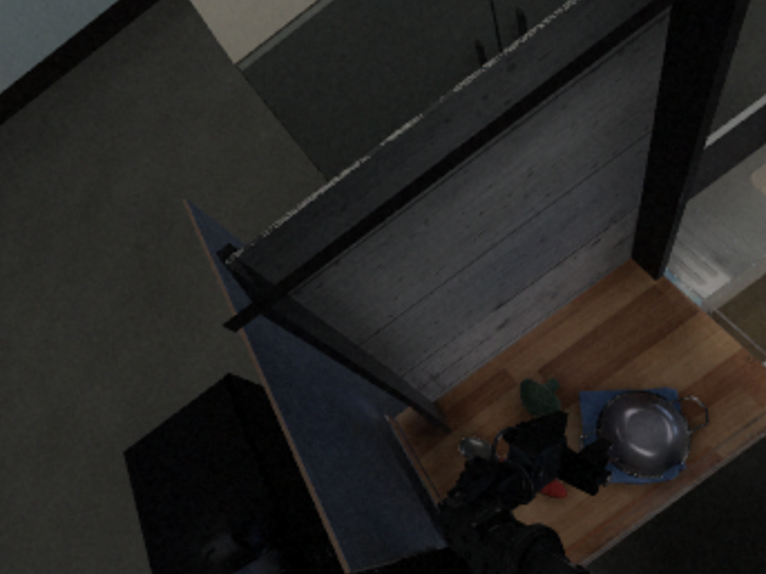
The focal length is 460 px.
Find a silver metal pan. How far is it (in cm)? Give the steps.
Location: (621, 421)
Opposite edges: (623, 471), (660, 395)
Size in pixels = √((660 − 623)² + (471 − 395)²) = 85 px
Physical size ≈ 9.3 cm
Depth = focal length × physical size / size in pixels = 460 × 9.3 / 85 = 50.3 cm
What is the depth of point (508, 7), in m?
0.88
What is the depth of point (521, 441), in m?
0.39
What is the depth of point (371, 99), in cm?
86.9
